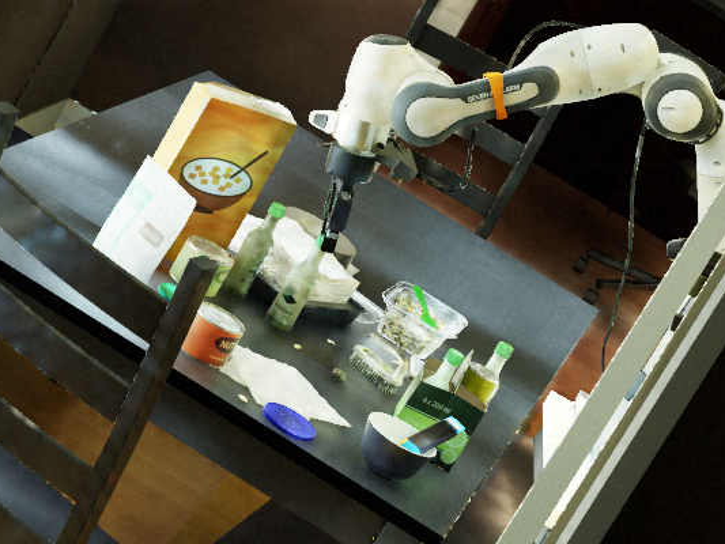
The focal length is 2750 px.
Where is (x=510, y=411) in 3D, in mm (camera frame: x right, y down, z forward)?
(254, 239, 4702)

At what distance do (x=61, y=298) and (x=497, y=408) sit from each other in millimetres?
949

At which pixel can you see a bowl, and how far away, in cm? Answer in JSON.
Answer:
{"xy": [376, 444], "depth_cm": 402.6}

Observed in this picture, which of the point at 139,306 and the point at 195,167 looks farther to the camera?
the point at 195,167

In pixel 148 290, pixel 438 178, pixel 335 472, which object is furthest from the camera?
pixel 438 178

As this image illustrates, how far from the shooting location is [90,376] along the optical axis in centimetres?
357.0

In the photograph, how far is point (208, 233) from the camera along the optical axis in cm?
447.1

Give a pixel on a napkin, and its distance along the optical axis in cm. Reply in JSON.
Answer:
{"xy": [270, 386], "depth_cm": 413.9}

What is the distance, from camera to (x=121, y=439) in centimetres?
355.9

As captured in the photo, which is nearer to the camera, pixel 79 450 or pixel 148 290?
pixel 148 290

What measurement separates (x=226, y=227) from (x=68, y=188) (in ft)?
0.892

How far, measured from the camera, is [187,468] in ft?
19.090

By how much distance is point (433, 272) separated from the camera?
5.247 metres

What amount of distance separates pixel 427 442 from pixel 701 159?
0.656 meters

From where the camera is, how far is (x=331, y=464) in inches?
157.43

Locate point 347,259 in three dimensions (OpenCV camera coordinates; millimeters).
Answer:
(-27, -23, 4869)

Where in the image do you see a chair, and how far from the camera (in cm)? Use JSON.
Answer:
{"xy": [6, 488], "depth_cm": 404.4}

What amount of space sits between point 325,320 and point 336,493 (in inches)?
24.68

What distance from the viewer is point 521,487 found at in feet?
17.700

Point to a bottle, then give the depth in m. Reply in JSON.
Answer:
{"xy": [256, 245], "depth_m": 4.435}

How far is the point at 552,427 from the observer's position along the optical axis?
4581mm
